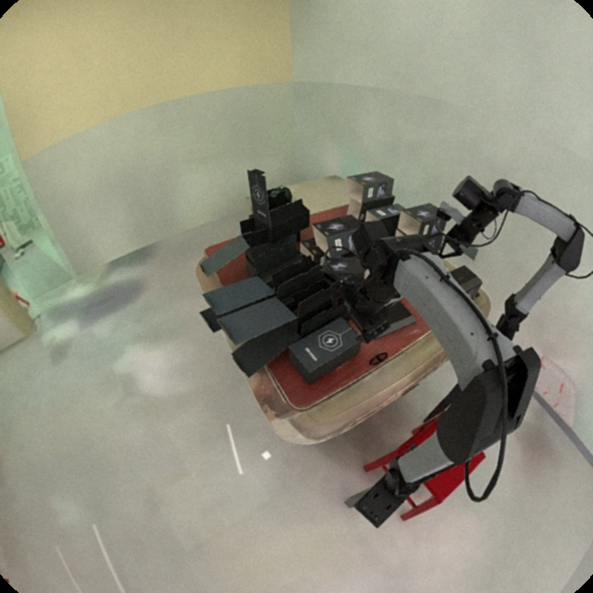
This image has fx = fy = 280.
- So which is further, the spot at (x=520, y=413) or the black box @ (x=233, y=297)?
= black box @ (x=233, y=297)
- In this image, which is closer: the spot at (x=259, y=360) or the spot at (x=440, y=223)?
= spot at (x=259, y=360)
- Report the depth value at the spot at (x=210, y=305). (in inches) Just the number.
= 26.6
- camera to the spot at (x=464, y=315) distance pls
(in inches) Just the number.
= 10.2
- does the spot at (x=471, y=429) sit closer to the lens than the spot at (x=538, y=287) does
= Yes
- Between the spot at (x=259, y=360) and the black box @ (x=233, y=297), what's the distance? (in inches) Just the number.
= 7.0
